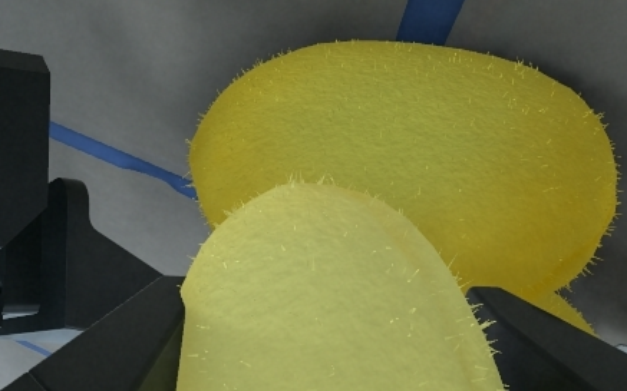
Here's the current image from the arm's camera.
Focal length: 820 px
<question>what is distance of the yellow plush toy @ [360, 271] to the camera
A. 0.086 m
B. 0.159 m
C. 0.046 m</question>
<answer>A</answer>
<question>what is distance of pixel [412, 252] to the camera
A. 0.092 m
B. 0.146 m</question>
<answer>A</answer>
<question>what is distance of pixel [218, 290] to the camera
A. 0.059 m
B. 0.090 m</question>
<answer>B</answer>
<question>what is distance of pixel [558, 129] to the camera
A. 0.265 m
B. 0.149 m</question>
<answer>B</answer>
<question>what is distance of pixel [256, 258] to the camera
A. 0.089 m
B. 0.040 m
C. 0.132 m
D. 0.060 m</question>
<answer>A</answer>
<question>what is distance of pixel [332, 327] to the camera
A. 0.169 m
B. 0.020 m
C. 0.041 m
D. 0.083 m</question>
<answer>D</answer>
<question>Next, the distance between pixel [317, 239] and the yellow plush toy @ [360, 271].</question>
<answer>0.006 m</answer>
